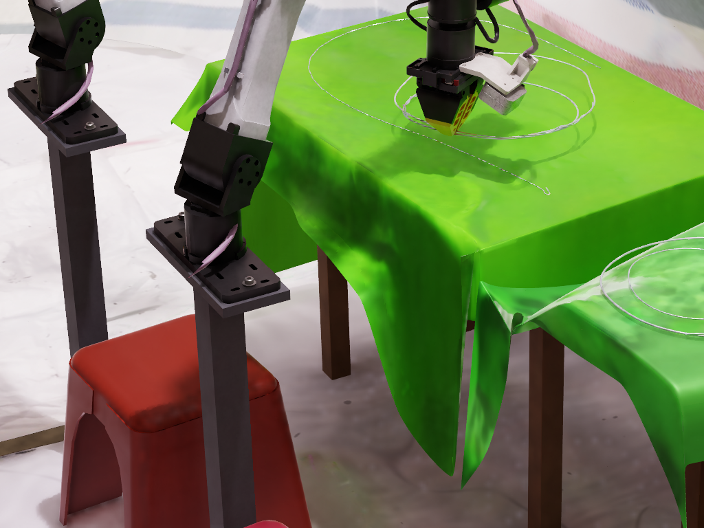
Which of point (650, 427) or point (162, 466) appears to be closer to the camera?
point (650, 427)

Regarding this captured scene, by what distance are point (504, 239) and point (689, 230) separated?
20.8 cm

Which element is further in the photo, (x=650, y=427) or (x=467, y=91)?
(x=467, y=91)

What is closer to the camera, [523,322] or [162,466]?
[523,322]

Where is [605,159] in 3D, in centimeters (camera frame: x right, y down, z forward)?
(30.7, -12.6, 264.9)

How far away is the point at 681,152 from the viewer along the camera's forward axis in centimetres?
266.1

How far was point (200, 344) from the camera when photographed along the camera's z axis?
8.107 feet

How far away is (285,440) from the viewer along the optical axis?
2.730m

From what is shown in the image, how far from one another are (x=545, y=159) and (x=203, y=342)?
49.5 centimetres

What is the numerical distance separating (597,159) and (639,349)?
1.540 ft

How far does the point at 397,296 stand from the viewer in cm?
259.4

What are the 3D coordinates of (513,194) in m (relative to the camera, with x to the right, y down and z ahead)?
(0.191, -0.082, 2.576)

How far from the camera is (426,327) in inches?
100.83

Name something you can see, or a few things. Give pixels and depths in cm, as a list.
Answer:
- light grey wire coil (605, 293): 232.4 cm

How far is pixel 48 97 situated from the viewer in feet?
8.988

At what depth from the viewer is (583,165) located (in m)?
2.637

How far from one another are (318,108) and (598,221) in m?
0.450

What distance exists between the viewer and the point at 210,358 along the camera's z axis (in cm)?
245.2
